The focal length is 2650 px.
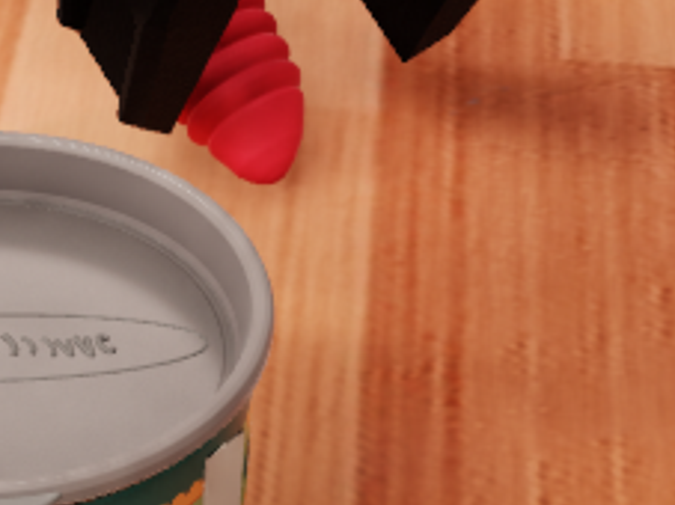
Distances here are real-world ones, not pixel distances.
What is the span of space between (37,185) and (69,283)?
18mm

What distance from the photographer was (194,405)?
0.295 meters

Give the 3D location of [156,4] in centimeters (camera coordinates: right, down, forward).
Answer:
(-2.6, -3.5, 37.4)

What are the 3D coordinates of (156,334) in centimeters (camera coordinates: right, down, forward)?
(-2.1, 0.9, 30.4)

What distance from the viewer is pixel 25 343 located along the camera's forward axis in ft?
0.989

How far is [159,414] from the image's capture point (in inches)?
11.53

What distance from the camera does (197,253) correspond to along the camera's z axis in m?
0.314

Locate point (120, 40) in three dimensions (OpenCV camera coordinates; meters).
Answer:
(-0.033, -0.032, 0.404)

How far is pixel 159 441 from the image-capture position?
278 mm

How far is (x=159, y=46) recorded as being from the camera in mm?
382

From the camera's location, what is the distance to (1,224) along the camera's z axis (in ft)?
1.048

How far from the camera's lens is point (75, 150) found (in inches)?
12.60

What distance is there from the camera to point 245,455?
0.302 meters
